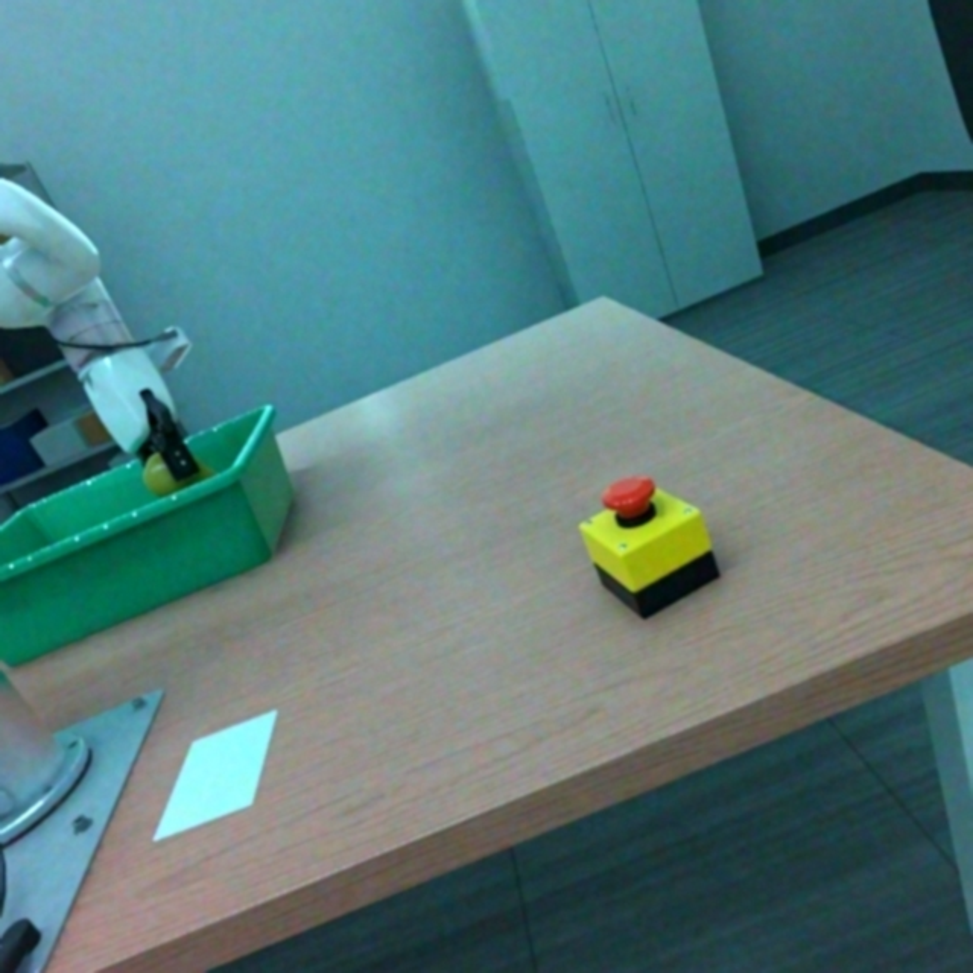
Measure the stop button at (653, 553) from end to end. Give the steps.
Physical size ≈ 9.6 cm
Edges: (614, 483), (680, 600)
Size in pixels = √((680 - 614)² + (600 - 483)²) = 134 px
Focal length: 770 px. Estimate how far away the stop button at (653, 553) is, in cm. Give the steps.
Depth = focal length × physical size / size in pixels = 770 × 9.6 / 134 = 55.2 cm
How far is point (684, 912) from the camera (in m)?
1.138
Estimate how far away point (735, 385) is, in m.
0.863
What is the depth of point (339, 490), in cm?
106.4
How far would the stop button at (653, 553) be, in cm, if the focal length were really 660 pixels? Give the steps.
Depth = focal length × physical size / size in pixels = 660 × 9.6 / 134 = 47.3 cm
